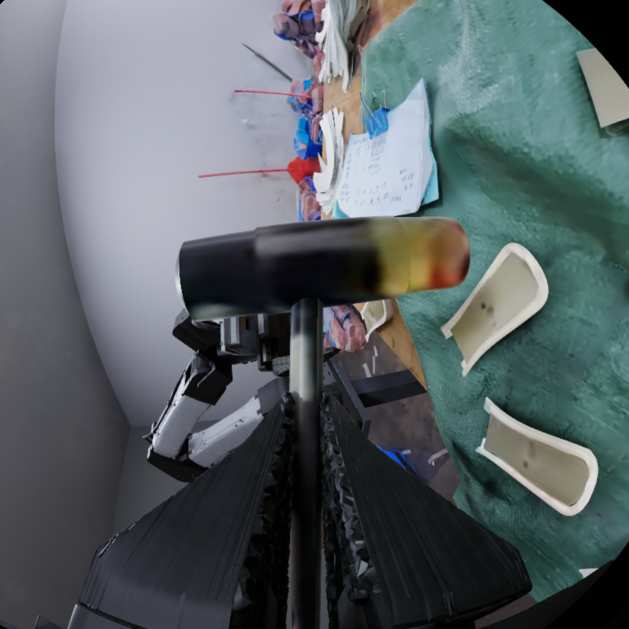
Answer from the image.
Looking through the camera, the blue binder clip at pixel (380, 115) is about 298 millimeters away.
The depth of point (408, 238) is 93 millimeters.
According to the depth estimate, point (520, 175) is 147 millimeters from the camera.
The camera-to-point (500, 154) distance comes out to 151 millimeters.
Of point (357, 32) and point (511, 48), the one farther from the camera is point (357, 32).
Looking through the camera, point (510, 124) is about 129 millimeters away.
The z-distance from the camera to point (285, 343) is 394 millimeters.
